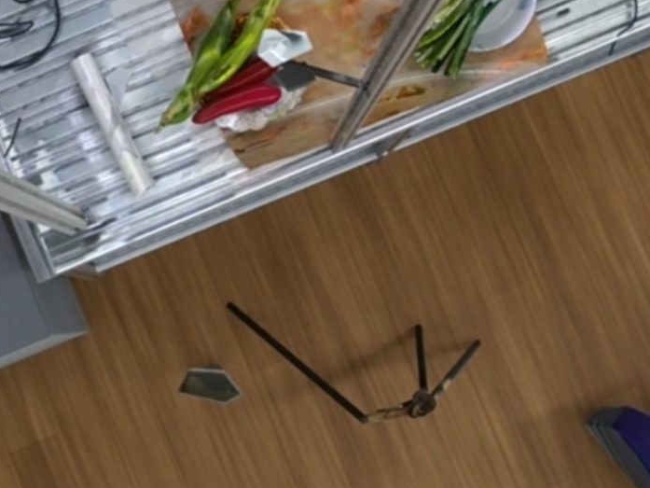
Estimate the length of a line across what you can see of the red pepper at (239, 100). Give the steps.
Physical span ≈ 15.5 cm
Endpoints: (194, 113), (280, 89)
Apparent span = √((280 − 194)² + (113 − 89)²) = 89 px
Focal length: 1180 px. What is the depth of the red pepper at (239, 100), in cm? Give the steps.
Distance = focal length × physical span ÷ apparent span = 1180 × 15.5 ÷ 89 = 205.5 cm
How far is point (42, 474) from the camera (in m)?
2.799
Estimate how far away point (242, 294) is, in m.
2.836
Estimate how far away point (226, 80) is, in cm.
206.5
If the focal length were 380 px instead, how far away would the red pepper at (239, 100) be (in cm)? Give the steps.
Distance = focal length × physical span ÷ apparent span = 380 × 15.5 ÷ 89 = 66.2 cm
